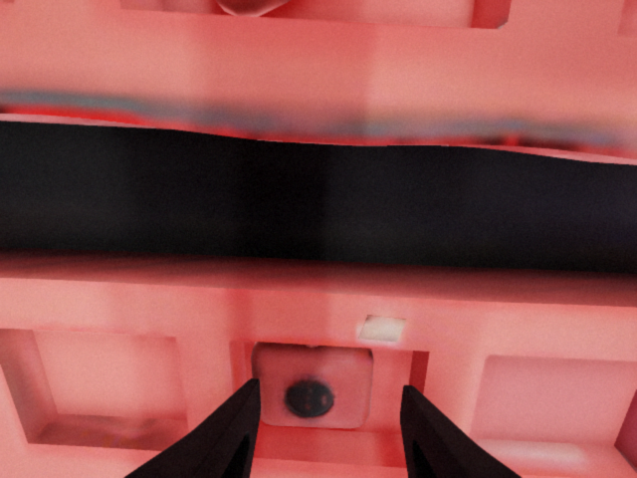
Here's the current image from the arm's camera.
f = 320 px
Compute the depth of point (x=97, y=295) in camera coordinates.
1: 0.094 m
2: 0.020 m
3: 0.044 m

1

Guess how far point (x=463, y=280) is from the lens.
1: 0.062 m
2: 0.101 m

2

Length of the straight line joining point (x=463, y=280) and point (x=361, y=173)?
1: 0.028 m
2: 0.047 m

2

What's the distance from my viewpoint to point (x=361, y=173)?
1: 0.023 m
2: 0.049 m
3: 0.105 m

3

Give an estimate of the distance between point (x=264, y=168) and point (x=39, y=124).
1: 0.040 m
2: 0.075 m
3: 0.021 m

2

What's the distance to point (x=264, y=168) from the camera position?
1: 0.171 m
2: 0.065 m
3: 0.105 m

3

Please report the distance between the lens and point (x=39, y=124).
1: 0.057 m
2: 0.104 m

2

